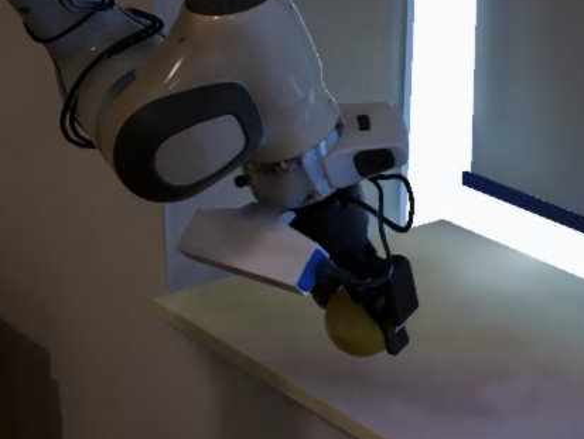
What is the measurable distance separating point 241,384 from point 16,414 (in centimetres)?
55.6

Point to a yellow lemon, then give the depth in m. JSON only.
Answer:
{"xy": [338, 319], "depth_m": 1.465}

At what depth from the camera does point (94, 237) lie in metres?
1.85

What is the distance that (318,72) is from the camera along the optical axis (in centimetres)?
133.4

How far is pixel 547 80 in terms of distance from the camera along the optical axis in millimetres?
1770

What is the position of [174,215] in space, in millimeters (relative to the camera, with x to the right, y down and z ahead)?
(-113, -3, 1717)

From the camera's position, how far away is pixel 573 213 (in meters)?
1.77

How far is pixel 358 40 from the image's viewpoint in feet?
5.87

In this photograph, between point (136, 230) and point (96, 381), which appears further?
point (96, 381)

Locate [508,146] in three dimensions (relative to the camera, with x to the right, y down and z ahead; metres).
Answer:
(0.224, -0.075, 1.841)

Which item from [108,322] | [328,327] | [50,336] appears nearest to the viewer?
[328,327]

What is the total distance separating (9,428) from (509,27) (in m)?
0.80

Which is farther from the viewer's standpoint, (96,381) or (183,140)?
(96,381)

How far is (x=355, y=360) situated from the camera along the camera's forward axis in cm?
158.1

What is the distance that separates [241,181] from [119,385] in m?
0.54

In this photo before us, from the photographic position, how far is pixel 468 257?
1.81m

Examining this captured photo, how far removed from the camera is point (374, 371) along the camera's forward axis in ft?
5.11

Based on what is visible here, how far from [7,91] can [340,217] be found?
672 mm
